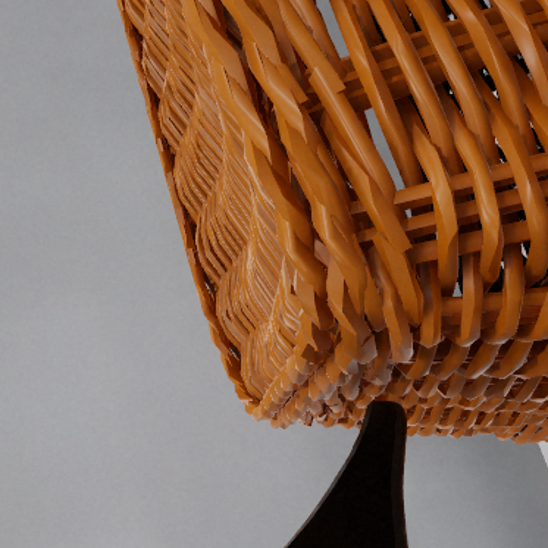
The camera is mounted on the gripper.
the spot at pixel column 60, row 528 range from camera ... 32 centimeters
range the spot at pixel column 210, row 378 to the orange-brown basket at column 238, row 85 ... 29 centimeters
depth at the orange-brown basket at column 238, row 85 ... 9 centimeters
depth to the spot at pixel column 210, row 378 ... 37 centimeters
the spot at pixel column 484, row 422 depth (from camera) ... 16 centimeters
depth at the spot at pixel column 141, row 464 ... 34 centimeters
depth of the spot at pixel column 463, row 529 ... 35 centimeters
